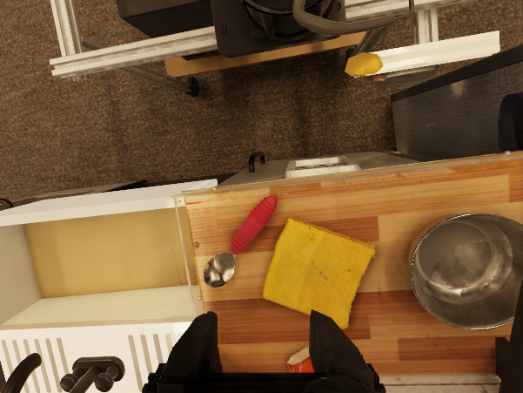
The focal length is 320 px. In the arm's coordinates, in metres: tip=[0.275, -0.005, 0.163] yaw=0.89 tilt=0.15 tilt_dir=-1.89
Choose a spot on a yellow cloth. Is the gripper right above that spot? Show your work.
Yellow cloth: pixel (318, 252)
Where the gripper would land: (282, 231)
Offset right in the image ≈ 0.040 m
Offset up in the image ≈ -0.021 m
Image right, in the arm's axes = (cos(yaw), sin(yaw)) = (cos(0.89), sin(0.89)) = (0.629, 0.777)
Image up, in the arm's axes = (-sin(yaw), cos(yaw)) = (-0.777, 0.629)
Move = offset right × image right + offset up × image up = 0.040 × (0.629, 0.777) + (-0.021) × (-0.777, 0.629) = (0.041, 0.018) m
New position = tip + move = (0.275, -0.005) + (0.041, 0.018) = (0.316, 0.013) m
Distance to move = √(0.041² + 0.018²) = 0.045 m
Lined up (within 0.02 m)? 0.045 ≥ 0.02, so no
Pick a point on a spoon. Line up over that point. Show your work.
Spoon: pixel (222, 263)
Where the gripper would land: (282, 231)
Offset right in the image ≈ -0.073 m
Offset up in the image ≈ -0.046 m
Image right, in the arm's axes = (cos(yaw), sin(yaw)) = (cos(0.89), sin(0.89)) = (0.629, 0.777)
Image up, in the arm's axes = (-sin(yaw), cos(yaw)) = (-0.777, 0.629)
Move = offset right × image right + offset up × image up = -0.073 × (0.629, 0.777) + (-0.046) × (-0.777, 0.629) = (-0.010, -0.086) m
New position = tip + move = (0.275, -0.005) + (-0.010, -0.086) = (0.265, -0.091) m
Distance to move = √((-0.010)² + (-0.086)²) = 0.087 m
Lined up before the move (within 0.02 m)? 0.087 ≥ 0.02, so no
